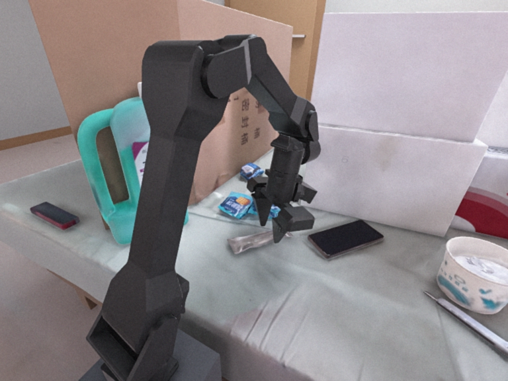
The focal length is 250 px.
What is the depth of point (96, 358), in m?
0.80
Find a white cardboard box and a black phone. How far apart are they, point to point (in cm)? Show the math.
White cardboard box: pixel (424, 178), depth ~ 54.2 cm
Black phone: pixel (333, 241), depth ~ 54.2 cm
Gap across the image ~ 24.3 cm
Depth gap = 54.2 - 54.2 = 0.0 cm
Total distance = sqrt(gap across the image**2 + depth gap**2) = sqrt(24.3**2 + 0.0**2) = 24.3 cm
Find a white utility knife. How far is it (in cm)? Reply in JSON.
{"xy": [456, 311], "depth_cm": 40.0}
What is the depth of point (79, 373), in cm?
76.4
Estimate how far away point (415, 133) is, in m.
0.52
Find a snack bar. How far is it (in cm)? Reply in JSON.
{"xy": [252, 242], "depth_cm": 52.2}
